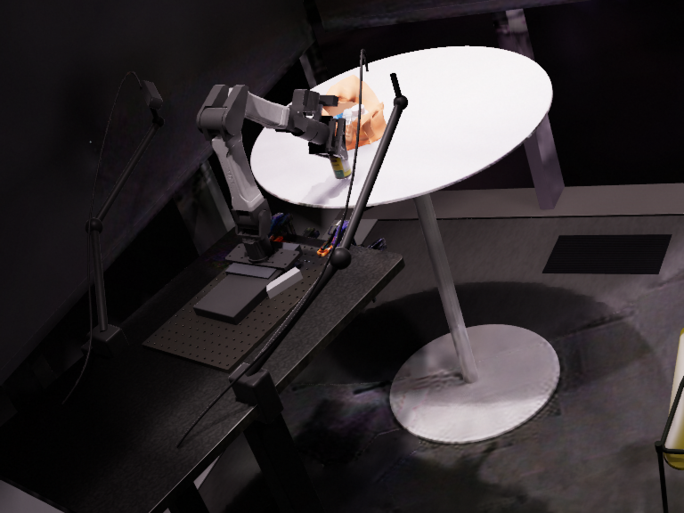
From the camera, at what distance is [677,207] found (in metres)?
4.30

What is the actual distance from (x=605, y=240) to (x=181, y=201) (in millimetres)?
1622

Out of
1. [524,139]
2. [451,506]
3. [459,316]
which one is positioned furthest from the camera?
[459,316]

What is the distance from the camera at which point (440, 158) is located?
300.3 cm

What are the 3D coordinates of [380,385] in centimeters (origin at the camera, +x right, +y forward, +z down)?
(13.9, 397.9, 46.1)

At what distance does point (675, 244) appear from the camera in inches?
162.48

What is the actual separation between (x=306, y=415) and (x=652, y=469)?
1252mm

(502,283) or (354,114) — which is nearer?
(354,114)

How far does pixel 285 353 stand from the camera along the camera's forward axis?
8.159ft

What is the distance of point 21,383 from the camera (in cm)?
327.9

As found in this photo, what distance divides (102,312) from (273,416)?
586mm

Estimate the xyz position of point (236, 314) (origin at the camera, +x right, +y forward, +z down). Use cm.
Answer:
(-24.8, 260.8, 13.7)

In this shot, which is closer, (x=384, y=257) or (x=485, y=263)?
(x=384, y=257)

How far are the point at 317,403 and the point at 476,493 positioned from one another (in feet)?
2.64

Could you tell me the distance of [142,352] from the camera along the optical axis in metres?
2.67

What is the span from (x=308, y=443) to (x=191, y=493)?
0.80 meters

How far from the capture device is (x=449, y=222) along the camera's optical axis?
474.0cm

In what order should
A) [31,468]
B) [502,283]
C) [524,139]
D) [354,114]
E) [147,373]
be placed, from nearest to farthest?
[31,468] < [147,373] < [524,139] < [354,114] < [502,283]

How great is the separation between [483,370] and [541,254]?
2.295ft

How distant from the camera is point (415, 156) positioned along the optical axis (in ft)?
10.02

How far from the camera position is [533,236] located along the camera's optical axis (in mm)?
4458

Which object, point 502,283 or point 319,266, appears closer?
point 319,266

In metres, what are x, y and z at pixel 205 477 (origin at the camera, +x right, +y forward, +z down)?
(-0.473, 3.844, 0.765)
